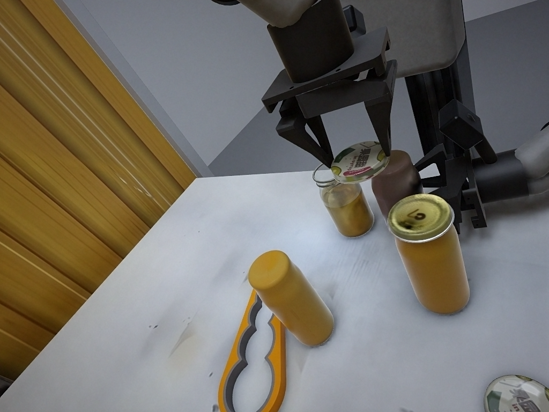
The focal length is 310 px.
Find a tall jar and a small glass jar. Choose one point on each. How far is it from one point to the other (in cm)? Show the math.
Tall jar: pixel (276, 280), depth ≈ 32.3 cm
Small glass jar: pixel (345, 203), depth ≈ 44.9 cm
Offset in the image plane ≈ 13.0 cm
Depth offset = 44.9 - 32.3 = 12.6 cm
Distance = √(offset in the image plane² + depth offset²) = √(13.0² + 12.6²) = 18.1 cm
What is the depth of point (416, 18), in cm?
46.2
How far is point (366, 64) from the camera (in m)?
0.216
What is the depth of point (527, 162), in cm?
33.3
